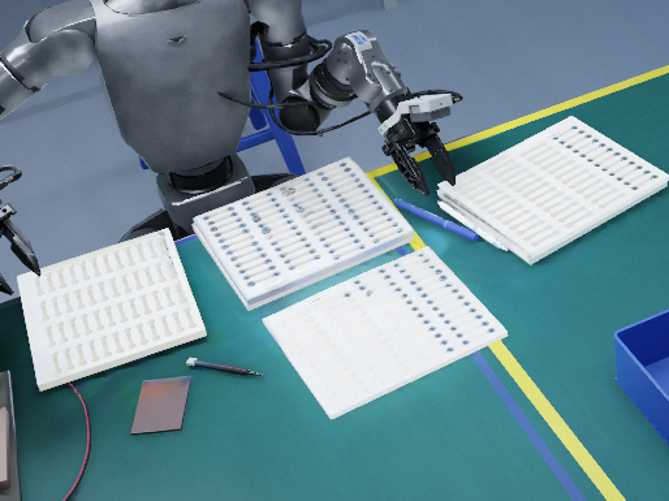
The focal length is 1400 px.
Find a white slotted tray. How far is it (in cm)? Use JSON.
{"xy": [389, 352], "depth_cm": 170.9}
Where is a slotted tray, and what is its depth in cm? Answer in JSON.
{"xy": [595, 177], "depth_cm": 193.2}
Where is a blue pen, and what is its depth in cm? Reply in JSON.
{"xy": [461, 230], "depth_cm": 188.0}
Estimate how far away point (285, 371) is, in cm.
171.2
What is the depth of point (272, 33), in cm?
191.4
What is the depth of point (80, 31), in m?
1.789
